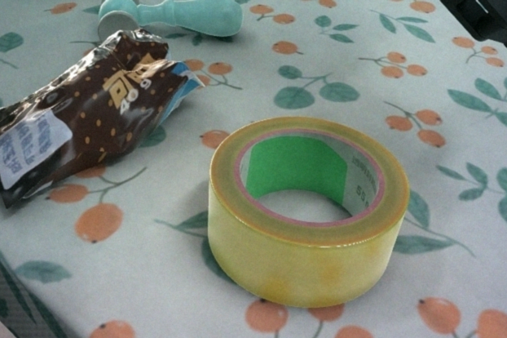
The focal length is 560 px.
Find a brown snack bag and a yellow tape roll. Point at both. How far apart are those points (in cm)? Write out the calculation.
Brown snack bag: pixel (112, 107), depth ≈ 34.9 cm
Yellow tape roll: pixel (326, 277), depth ≈ 26.9 cm
Gap across the image ≈ 15.2 cm
Depth gap = 34.9 − 26.9 = 8.0 cm
Straight-line distance = √(gap across the image² + depth gap²) = √(15.2² + 8.0²) = 17.2 cm
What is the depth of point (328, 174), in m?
0.34
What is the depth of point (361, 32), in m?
0.53
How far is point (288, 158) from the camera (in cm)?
33.4
